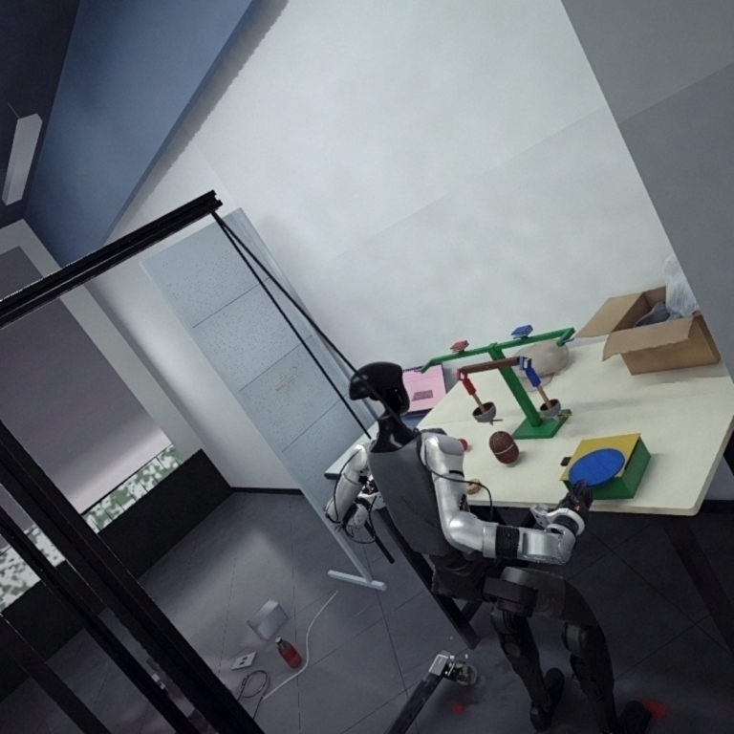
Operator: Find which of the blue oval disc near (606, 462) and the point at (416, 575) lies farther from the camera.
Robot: the point at (416, 575)
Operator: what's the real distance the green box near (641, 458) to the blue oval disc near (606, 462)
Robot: about 0.09 m
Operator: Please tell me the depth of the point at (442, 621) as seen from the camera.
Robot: about 2.50 m
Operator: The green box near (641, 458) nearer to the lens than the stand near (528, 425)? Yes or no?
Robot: yes
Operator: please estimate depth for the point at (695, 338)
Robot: about 1.55 m
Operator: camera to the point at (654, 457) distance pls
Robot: about 1.37 m
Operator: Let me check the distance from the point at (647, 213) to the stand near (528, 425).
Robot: about 0.71 m
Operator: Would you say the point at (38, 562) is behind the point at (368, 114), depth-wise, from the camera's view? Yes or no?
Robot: no
